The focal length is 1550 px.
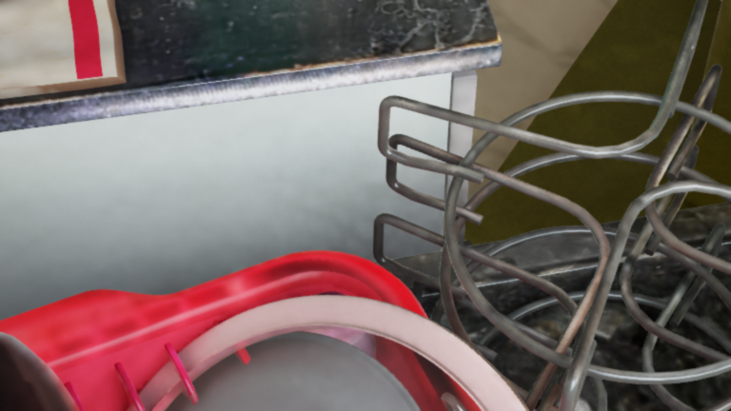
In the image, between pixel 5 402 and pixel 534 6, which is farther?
pixel 534 6

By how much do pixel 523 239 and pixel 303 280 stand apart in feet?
0.465

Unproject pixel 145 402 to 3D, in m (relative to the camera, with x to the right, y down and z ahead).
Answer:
(-0.092, 0.082, 0.644)

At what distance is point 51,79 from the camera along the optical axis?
0.911 m

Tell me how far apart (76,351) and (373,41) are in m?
0.376

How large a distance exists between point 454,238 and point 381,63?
31.6 cm

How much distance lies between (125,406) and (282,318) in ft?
0.276

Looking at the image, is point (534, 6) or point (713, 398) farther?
point (534, 6)

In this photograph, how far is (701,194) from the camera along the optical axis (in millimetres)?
1607

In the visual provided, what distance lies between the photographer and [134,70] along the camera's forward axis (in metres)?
0.927

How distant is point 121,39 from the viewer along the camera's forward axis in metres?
0.943

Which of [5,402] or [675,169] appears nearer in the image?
[5,402]

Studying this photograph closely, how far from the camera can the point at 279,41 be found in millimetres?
943

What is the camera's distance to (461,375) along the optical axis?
1.900 ft

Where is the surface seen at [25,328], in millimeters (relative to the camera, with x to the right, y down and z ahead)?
(-139, 50, 631)

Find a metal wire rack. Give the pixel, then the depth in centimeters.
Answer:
(581, 311), 62.1 centimeters

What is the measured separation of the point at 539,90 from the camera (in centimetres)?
214.1

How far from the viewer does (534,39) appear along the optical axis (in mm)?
2206
